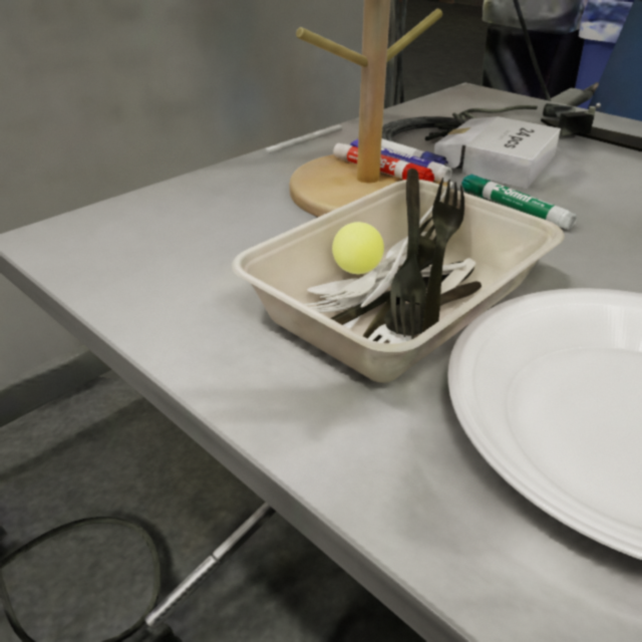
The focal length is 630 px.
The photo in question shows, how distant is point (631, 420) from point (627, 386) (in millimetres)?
32

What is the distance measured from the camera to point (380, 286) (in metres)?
0.444

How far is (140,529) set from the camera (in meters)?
1.161

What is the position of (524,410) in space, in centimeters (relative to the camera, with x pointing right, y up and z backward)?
(12.3, -5.4, -37.9)

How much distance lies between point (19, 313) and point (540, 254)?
3.520 feet

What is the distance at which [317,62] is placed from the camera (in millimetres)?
1508

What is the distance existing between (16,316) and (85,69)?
48.1 cm

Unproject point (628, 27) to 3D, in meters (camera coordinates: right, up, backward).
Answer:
(0.580, 0.553, -1.182)

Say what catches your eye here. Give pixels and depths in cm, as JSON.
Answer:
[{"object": "white cardboard box", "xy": [522, 142], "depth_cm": 68.1}, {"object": "black plastic fork", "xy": [445, 214], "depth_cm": 49.9}, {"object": "yellow ball", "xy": [364, 242], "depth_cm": 46.6}]

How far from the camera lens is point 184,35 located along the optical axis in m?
1.228

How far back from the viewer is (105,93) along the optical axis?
116.2cm

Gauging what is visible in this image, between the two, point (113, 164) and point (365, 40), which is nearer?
point (365, 40)

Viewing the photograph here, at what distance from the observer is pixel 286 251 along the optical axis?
0.463 m

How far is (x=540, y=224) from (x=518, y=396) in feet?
0.529

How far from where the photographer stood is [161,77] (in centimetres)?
122.9

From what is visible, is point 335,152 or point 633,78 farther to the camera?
point 633,78

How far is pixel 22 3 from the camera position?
1003 mm

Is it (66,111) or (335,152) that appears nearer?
(335,152)
